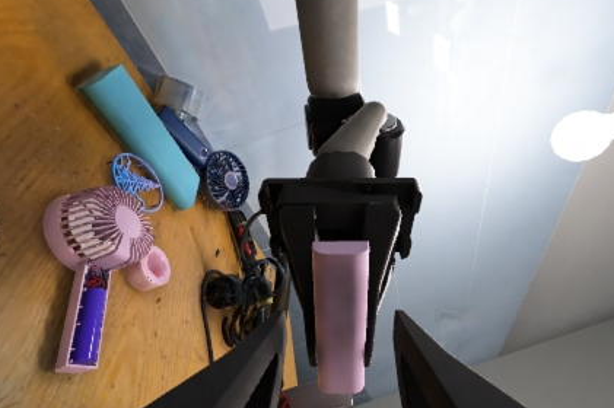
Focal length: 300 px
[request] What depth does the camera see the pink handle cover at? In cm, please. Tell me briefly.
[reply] Close to 11.8 cm.
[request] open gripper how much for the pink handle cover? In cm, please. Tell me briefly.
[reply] 2.2 cm, roughly.
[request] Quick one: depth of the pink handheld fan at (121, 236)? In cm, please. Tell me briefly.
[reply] It's about 23.9 cm away.
